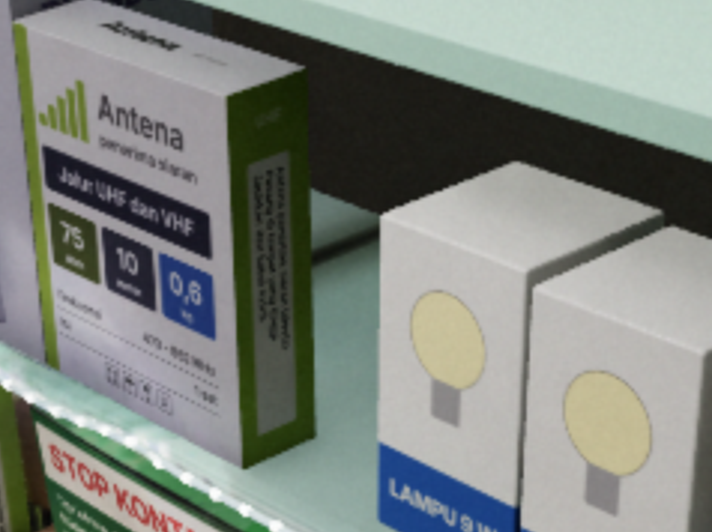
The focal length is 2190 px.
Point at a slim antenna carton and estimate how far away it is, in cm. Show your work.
Position in the image: (121, 144)
Edges: (159, 21), (171, 433)
Apparent span = sqrt((171 - 159)**2 + (433 - 21)**2) = 412 px
Actual span ~ 26.1 cm
Depth = focal length * actual span / apparent span = 2190 * 26.1 / 412 = 138.7 cm
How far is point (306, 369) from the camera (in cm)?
138.5
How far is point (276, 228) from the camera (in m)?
1.32
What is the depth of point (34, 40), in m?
1.39
